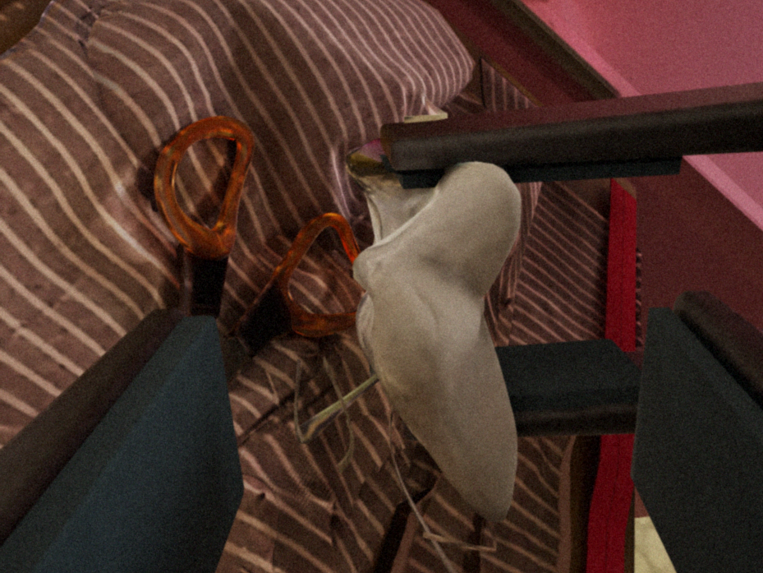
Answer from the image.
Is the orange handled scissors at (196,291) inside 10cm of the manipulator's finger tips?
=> No
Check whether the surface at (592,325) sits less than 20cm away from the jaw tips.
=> No
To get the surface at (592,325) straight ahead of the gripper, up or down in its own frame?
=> It's down.
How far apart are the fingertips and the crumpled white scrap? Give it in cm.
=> That's about 0.8cm.
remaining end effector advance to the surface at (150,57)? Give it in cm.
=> Something like 19.8cm.
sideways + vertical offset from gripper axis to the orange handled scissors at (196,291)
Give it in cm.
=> Shift 7.2cm left and 4.0cm down.
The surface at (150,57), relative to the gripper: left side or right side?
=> I'm going with left.
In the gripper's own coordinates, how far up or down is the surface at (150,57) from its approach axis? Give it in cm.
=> Move 2.7cm up.
